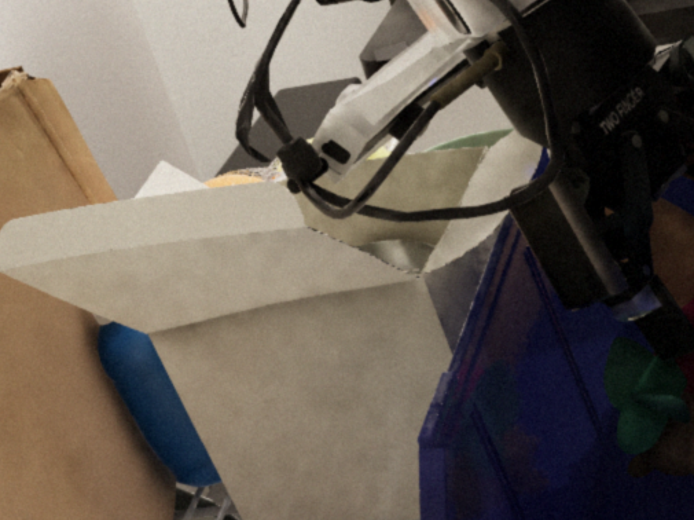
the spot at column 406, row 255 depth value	90.5 centimetres
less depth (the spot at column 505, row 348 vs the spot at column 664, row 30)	The spot at column 505, row 348
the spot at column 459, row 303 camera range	80.8 centimetres
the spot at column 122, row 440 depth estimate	90.3 centimetres
